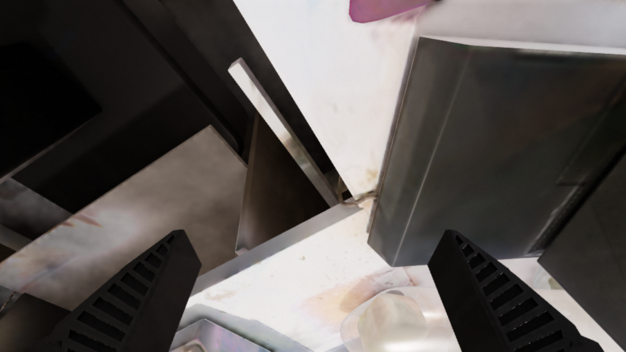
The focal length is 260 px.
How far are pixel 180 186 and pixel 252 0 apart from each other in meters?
0.54

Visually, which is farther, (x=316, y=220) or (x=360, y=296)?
(x=360, y=296)

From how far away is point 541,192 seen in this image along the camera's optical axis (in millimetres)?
284

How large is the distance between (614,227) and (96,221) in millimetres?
941

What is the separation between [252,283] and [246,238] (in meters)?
0.07

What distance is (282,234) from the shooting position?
1.273ft

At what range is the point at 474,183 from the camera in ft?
0.86

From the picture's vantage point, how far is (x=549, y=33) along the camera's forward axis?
0.24 m

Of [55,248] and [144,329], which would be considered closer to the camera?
[144,329]

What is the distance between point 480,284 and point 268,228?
1.441 ft

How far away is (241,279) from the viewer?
38.7cm

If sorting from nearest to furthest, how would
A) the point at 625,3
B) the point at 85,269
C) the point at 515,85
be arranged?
the point at 515,85 → the point at 625,3 → the point at 85,269

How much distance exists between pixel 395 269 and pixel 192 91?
23.59 inches

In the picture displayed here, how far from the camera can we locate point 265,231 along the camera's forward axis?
0.48 m

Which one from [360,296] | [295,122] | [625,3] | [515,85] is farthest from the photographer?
[295,122]

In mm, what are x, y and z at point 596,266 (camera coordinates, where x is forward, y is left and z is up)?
(274, -297, -95)

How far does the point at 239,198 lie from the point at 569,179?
617 millimetres

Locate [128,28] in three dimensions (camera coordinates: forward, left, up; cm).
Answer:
(55.3, 39.0, 31.2)

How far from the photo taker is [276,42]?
0.720 ft

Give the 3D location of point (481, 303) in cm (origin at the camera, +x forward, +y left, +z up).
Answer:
(8.6, -5.5, -4.2)

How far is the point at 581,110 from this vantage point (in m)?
0.23

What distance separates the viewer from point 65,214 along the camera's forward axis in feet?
3.77

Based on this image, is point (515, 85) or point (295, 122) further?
point (295, 122)
